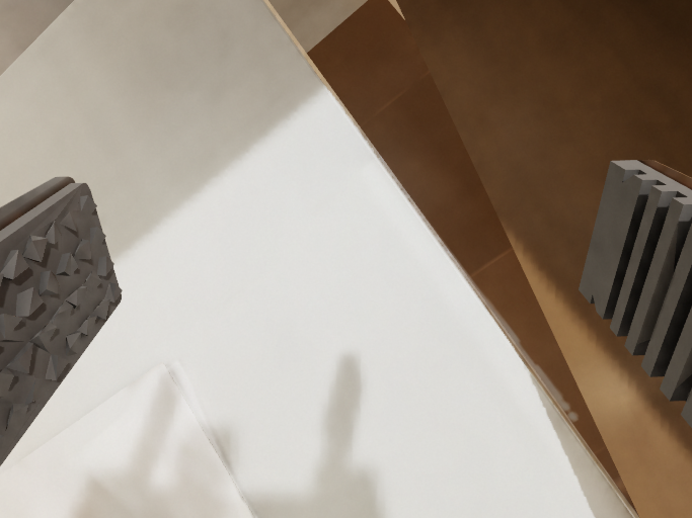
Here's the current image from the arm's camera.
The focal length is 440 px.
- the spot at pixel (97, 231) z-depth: 2.7 inches
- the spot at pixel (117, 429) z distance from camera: 10.8 inches
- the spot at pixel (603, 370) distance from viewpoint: 7.2 inches
